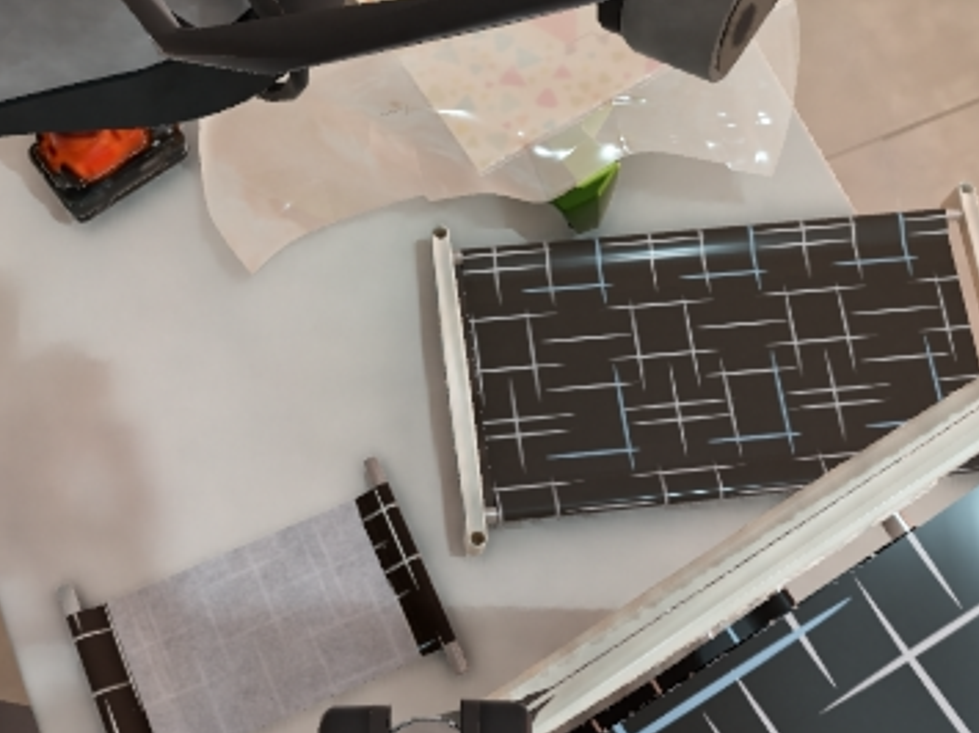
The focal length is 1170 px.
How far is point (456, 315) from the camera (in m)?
0.918
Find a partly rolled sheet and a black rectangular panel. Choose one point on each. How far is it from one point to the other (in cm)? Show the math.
Partly rolled sheet: pixel (299, 635), depth ~ 88.0 cm
Black rectangular panel: pixel (712, 362), depth ~ 92.6 cm
Offset in the image plane ~ 38.3 cm
Depth offset = 92.6 - 88.0 = 4.6 cm
Total distance = sqrt(offset in the image plane**2 + depth offset**2) = sqrt(38.3**2 + 4.6**2) = 38.6 cm
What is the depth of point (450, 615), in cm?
88.8
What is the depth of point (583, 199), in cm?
91.1
